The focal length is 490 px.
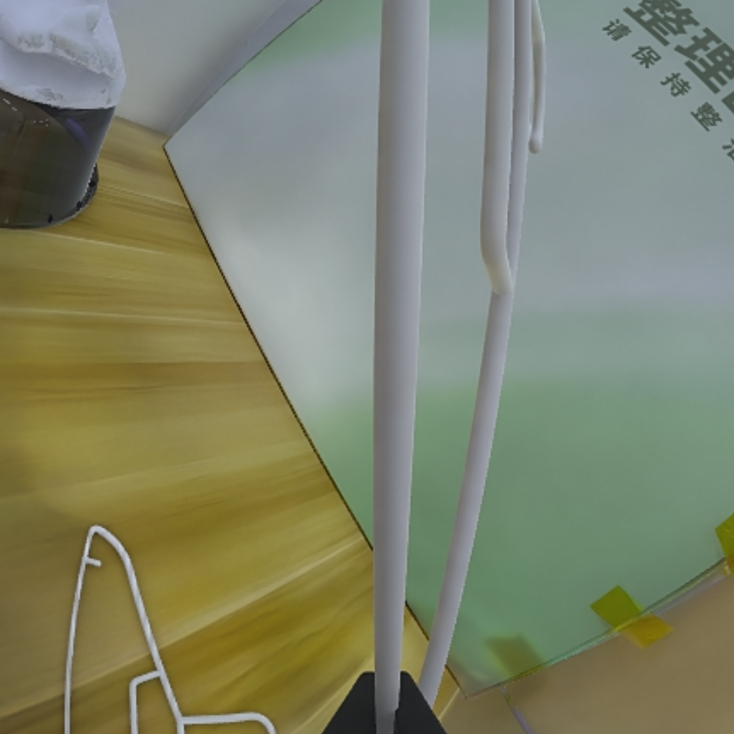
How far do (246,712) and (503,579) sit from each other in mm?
375

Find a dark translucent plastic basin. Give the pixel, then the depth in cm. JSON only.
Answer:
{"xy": [17, 183], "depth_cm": 45.3}

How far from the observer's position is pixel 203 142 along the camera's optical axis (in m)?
0.842

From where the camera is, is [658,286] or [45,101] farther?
[658,286]

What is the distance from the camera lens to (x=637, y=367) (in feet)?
1.792

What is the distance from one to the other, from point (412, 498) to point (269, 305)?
1.211ft

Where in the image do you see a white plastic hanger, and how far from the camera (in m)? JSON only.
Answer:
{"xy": [389, 390], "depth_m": 0.042}

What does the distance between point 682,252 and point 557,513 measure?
14.88 inches

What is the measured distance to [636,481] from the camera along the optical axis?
0.538 metres

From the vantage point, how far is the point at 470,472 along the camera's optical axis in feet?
0.393

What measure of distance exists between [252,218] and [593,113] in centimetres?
56.7

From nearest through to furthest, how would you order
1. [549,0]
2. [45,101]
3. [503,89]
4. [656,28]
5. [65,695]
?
[503,89], [65,695], [45,101], [656,28], [549,0]

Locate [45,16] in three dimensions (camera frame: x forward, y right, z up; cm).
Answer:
(33.9, -34.9, 36.6)

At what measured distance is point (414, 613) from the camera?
0.638 meters

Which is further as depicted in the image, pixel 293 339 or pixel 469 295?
pixel 293 339

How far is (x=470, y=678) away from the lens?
0.597 m

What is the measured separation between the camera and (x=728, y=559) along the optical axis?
47.2 centimetres

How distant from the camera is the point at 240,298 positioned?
78.2 cm

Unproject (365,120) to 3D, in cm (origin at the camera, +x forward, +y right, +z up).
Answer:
(70.7, -0.6, 39.4)
